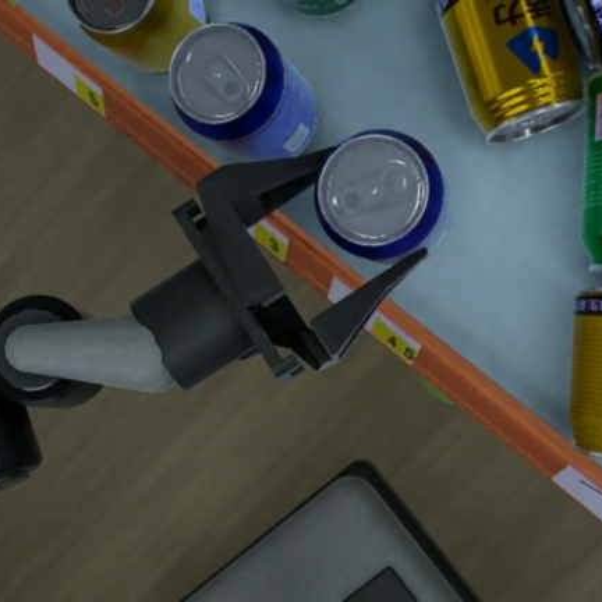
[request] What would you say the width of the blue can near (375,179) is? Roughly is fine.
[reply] Around 6 centimeters, I'd say.
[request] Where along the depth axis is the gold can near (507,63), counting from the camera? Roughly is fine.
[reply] 53 centimeters or so.
